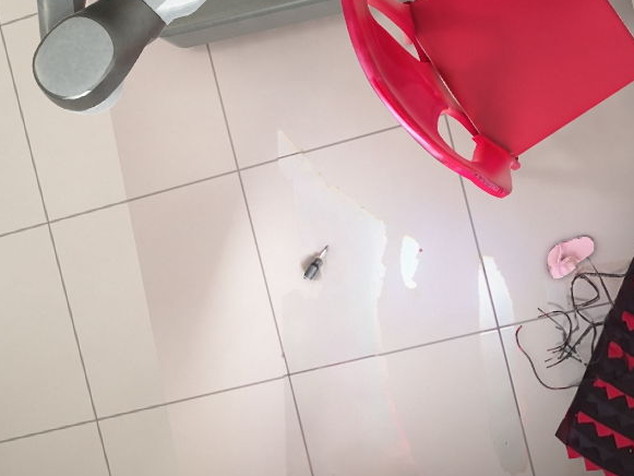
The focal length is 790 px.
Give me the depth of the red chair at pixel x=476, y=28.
5.6 feet.
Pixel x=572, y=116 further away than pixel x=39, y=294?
No.
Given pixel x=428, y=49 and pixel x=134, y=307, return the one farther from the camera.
Pixel x=134, y=307.
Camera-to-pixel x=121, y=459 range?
7.8 feet.
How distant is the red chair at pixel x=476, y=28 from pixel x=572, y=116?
0.9 feet.
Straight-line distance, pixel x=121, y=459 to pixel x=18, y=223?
2.5 feet.
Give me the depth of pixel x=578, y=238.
7.0 feet.
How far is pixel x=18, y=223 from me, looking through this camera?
7.8 feet.
